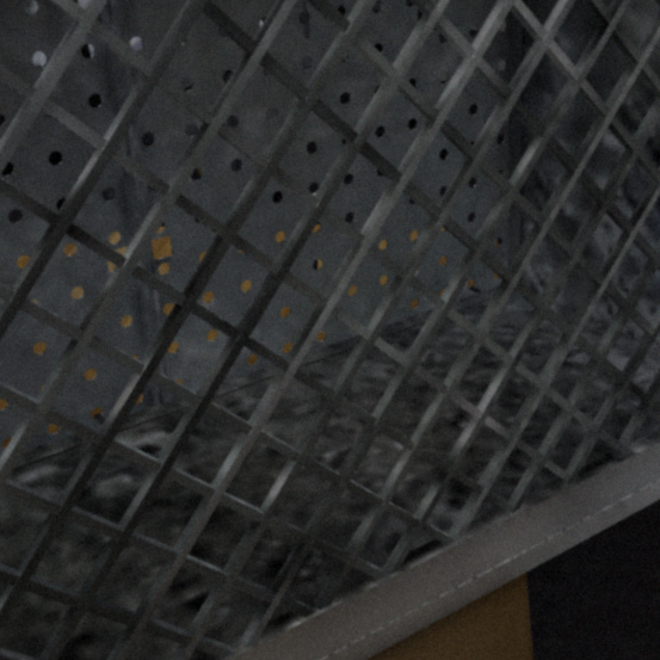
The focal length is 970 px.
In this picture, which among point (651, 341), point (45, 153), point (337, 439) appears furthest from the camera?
point (337, 439)

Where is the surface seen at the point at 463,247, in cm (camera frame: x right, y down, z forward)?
(9.2, -5.7, 66.8)

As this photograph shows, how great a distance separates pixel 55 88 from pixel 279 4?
0.738 ft

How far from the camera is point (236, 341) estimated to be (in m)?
0.31

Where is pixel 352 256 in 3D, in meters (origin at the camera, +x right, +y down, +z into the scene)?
(0.008, -0.026, 0.330)

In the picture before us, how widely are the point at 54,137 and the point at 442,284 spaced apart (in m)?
0.29

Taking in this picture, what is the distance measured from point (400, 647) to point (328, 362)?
22.0cm

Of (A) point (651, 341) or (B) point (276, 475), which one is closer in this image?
(A) point (651, 341)

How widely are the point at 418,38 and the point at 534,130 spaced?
0.07 meters

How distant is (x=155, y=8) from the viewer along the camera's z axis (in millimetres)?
483

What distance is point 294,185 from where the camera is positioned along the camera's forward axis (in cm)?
30.7

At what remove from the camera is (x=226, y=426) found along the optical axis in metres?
0.53

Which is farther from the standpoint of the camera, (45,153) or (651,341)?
(45,153)

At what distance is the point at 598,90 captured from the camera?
56.2cm

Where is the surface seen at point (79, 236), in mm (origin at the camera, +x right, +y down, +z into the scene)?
(-71, -27, 272)

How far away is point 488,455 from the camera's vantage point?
49.6cm

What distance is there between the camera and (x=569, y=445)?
0.50 meters

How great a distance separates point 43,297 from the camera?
0.51m

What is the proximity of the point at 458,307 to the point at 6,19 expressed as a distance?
341mm

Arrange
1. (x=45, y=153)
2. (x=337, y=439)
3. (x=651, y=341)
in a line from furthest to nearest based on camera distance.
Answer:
(x=337, y=439) → (x=45, y=153) → (x=651, y=341)

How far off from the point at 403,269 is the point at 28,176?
0.756 feet

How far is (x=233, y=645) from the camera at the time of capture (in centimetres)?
36.4
